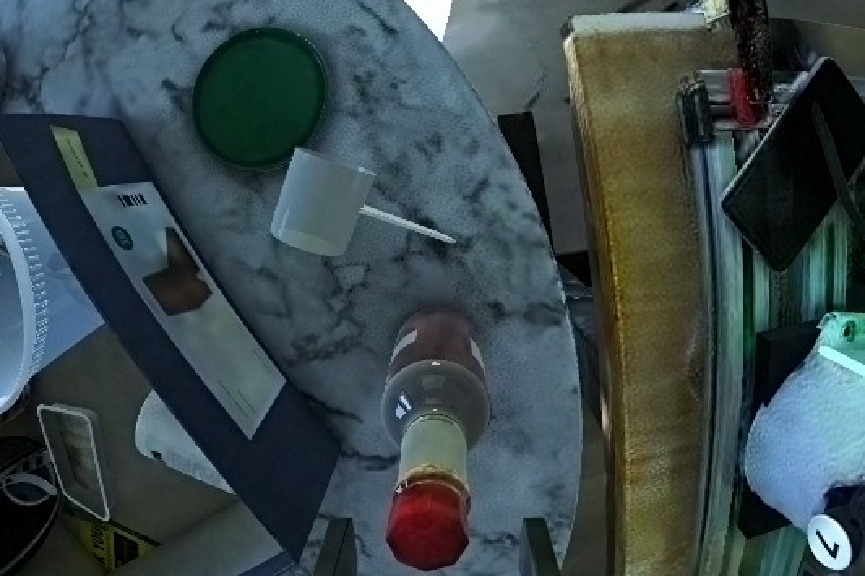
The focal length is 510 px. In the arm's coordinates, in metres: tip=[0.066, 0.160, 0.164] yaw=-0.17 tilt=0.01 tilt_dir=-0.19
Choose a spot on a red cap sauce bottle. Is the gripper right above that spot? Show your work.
Red cap sauce bottle: at (417, 396)
Spot straight below the gripper: (440, 422)
Offset right in the image: about -0.009 m
Offset up in the image: about 0.021 m
Image right, in the arm's axes = (cos(yaw), sin(yaw)) = (cos(-0.17), sin(-0.17)) = (0.986, -0.169)
Image up, in the arm's axes = (-sin(yaw), cos(yaw)) = (0.169, 0.986)
Move = offset right * image right + offset up * image up = -0.009 * (0.986, -0.169) + 0.021 * (0.169, 0.986) = (-0.005, 0.022) m
New position = tip + move = (0.066, 0.160) + (-0.005, 0.022) = (0.061, 0.182) m
Length of the move = sqrt((-0.005)^2 + 0.022^2) = 0.023 m
Lined up (within 0.02 m)? 0.023 >= 0.02, so no
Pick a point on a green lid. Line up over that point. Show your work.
Green lid: at (257, 127)
Spot straight below the gripper: (440, 422)
Offset right in the image: about -0.105 m
Offset up in the image: about 0.143 m
Image right, in the arm's axes = (cos(yaw), sin(yaw)) = (cos(-0.17), sin(-0.17)) = (0.986, -0.169)
Image up, in the arm's axes = (-sin(yaw), cos(yaw)) = (0.169, 0.986)
Move = offset right * image right + offset up * image up = -0.105 * (0.986, -0.169) + 0.143 * (0.169, 0.986) = (-0.079, 0.159) m
New position = tip + move = (0.066, 0.160) + (-0.079, 0.159) = (-0.013, 0.319) m
Length of the move = sqrt((-0.079)^2 + 0.159^2) = 0.178 m
Lined up to begin with (within 0.02 m)? 0.178 >= 0.02, so no
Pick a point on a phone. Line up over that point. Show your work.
Phone: at (774, 179)
Spot straight below the gripper: (440, 422)
Offset right in the image: about 0.209 m
Offset up in the image: about 0.121 m
Image right, in the arm's axes = (cos(yaw), sin(yaw)) = (cos(-0.17), sin(-0.17)) = (0.986, -0.169)
Image up, in the arm's axes = (-sin(yaw), cos(yaw)) = (0.169, 0.986)
Move = offset right * image right + offset up * image up = 0.209 * (0.986, -0.169) + 0.121 * (0.169, 0.986) = (0.227, 0.084) m
New position = tip + move = (0.066, 0.160) + (0.227, 0.084) = (0.293, 0.244) m
Length of the move = sqrt(0.227^2 + 0.084^2) = 0.242 m
Lined up to begin with (within 0.02 m)? 0.242 >= 0.02, so no
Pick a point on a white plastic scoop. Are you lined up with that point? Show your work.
White plastic scoop: at (322, 210)
Spot straight below the gripper: (440, 422)
Offset right in the image: about -0.059 m
Offset up in the image: about 0.093 m
Image right, in the arm's axes = (cos(yaw), sin(yaw)) = (cos(-0.17), sin(-0.17)) = (0.986, -0.169)
Image up, in the arm's axes = (-sin(yaw), cos(yaw)) = (0.169, 0.986)
Move = offset right * image right + offset up * image up = -0.059 * (0.986, -0.169) + 0.093 * (0.169, 0.986) = (-0.042, 0.102) m
New position = tip + move = (0.066, 0.160) + (-0.042, 0.102) = (0.024, 0.262) m
Length of the move = sqrt((-0.042)^2 + 0.102^2) = 0.110 m
Lined up (within 0.02 m)? 0.110 >= 0.02, so no
